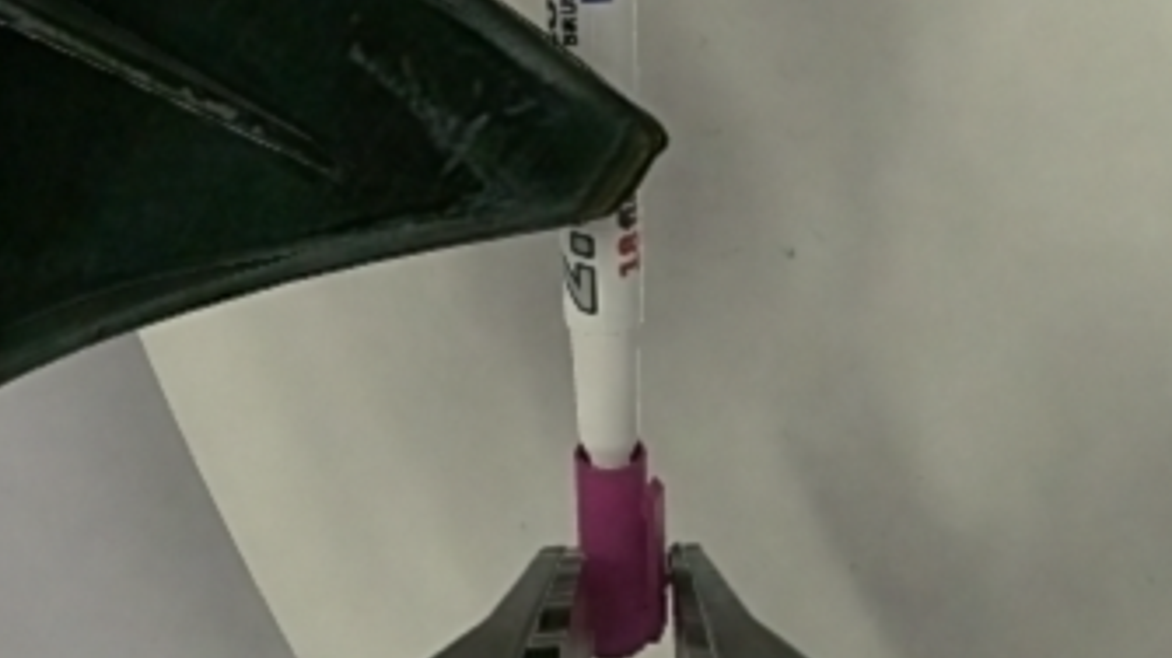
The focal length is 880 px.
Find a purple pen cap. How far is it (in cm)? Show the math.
Position in the image: (631, 575)
Opposite edges: (577, 552), (664, 547)
Apparent size = √((664 − 577)² + (552 − 547)²) = 87 px
Physical size ≈ 1.4 cm
Distance from the camera = focal length × physical size / apparent size = 880 × 1.4 / 87 = 14.2 cm
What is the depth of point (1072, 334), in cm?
15.3
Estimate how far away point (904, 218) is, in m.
0.17
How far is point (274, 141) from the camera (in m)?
0.08
